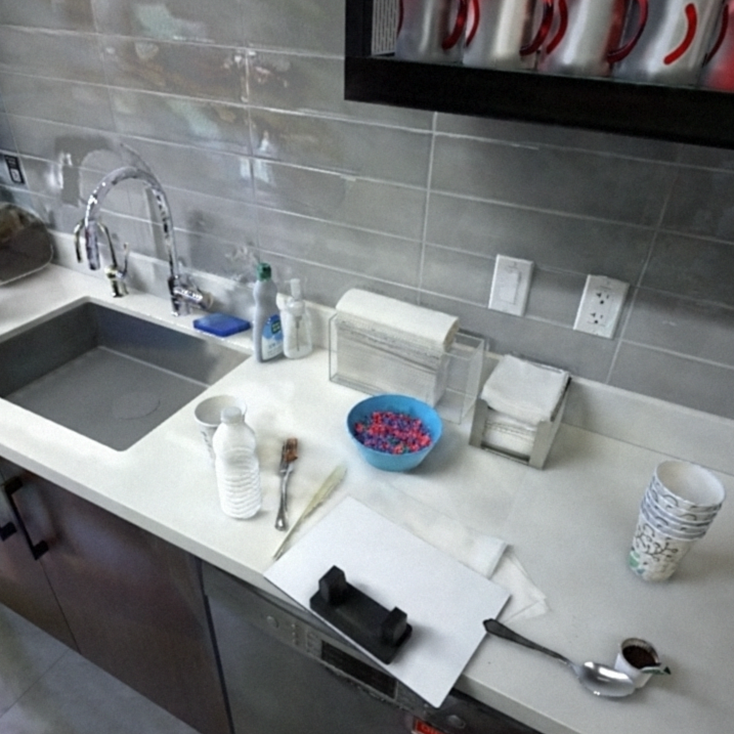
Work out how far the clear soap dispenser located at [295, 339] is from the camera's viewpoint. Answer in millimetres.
Depth: 1300 mm.
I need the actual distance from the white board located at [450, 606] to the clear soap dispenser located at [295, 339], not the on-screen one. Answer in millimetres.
roughly 699 mm
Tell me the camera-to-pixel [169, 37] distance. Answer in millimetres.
It's about 1183 mm away.
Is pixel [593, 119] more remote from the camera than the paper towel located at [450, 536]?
No.
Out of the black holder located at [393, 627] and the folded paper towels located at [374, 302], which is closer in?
The closer one is the black holder.
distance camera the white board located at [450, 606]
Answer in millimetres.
It's about 798 mm away.
